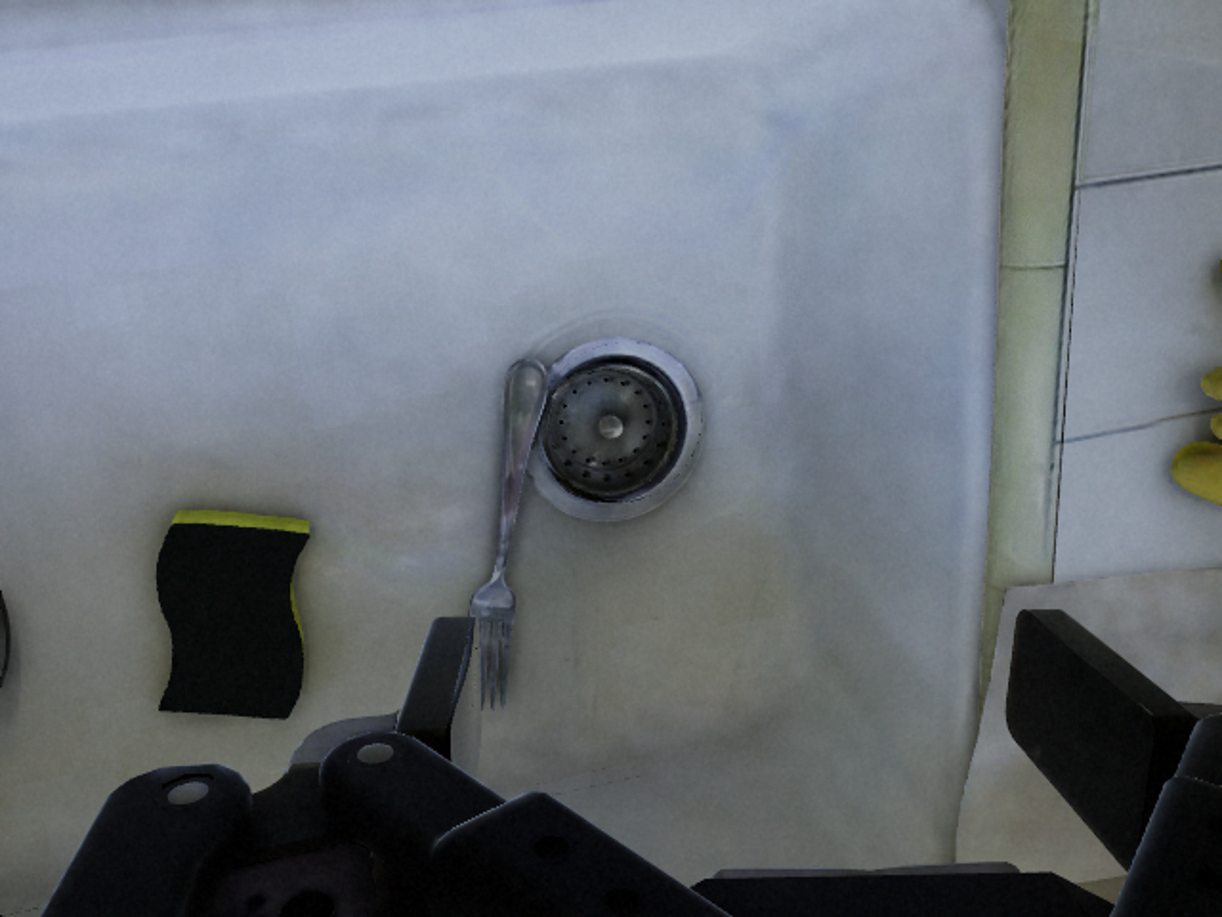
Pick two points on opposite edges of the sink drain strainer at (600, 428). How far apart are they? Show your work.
True size ≈ 8.3 cm
Opposite edges: (542, 428), (677, 428)
Apparent size = 677 − 542 = 135 px
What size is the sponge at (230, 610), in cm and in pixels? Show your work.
True size ≈ 11.7 cm
Opposite edges: (226, 714), (234, 512)
Apparent size = √((234 − 226)² + (714 − 512)²) = 202 px
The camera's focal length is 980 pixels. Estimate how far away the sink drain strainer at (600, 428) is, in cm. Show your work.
Distance = focal length × true size / apparent size = 980 × 8.3 / 135 = 60.3 cm
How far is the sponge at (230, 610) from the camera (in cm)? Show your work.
Distance = focal length × true size / apparent size = 980 × 11.7 / 202 = 56.8 cm
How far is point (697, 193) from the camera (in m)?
0.544
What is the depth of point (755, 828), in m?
0.568
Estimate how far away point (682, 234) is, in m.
0.549
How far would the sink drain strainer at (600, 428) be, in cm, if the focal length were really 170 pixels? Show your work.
Distance = focal length × true size / apparent size = 170 × 8.3 / 135 = 10.5 cm
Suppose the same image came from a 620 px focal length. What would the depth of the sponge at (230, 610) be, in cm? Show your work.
Distance = focal length × true size / apparent size = 620 × 11.7 / 202 = 35.9 cm
